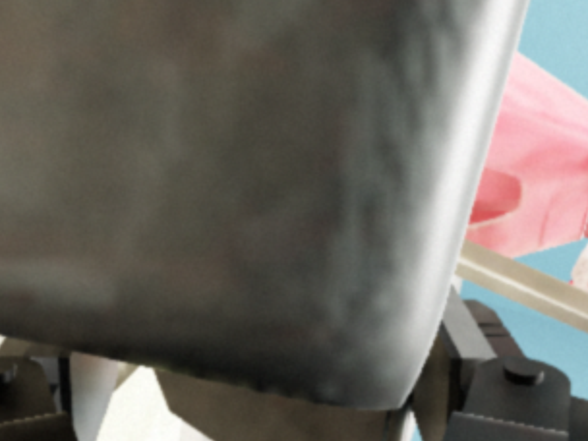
distance from pixel (409, 211) to the metal frame stand at (478, 269)?
A: 20.0 inches
B: 13.3 inches
C: 30.1 inches
D: 45.3 inches
B: 13.3 inches
What distance separates pixel (542, 242) from pixel (277, 401)?
A: 15.8 inches
B: 27.7 inches
A: 15.8 inches
I want to know how far pixel (277, 401) is from the camera.
A: 1.3 inches
B: 6.0 inches
C: 2.8 inches
B: 6.0 inches
Camera-to-metal frame stand at (478, 269) range?
A: 9.2 inches
B: 15.1 inches
B: 15.1 inches
